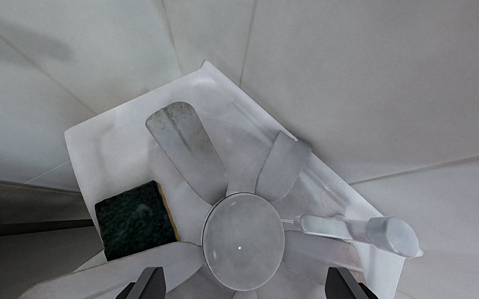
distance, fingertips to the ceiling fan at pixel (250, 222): 6.6 cm
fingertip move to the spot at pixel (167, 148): left 9.5 cm; up 4.1 cm; forward 11.3 cm
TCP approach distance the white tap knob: 6.7 cm
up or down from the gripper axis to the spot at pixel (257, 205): down
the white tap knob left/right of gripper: right
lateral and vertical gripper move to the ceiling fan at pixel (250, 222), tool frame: right 0.9 cm; down 2.3 cm
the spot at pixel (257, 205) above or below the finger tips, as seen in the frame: above
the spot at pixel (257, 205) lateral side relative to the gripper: right
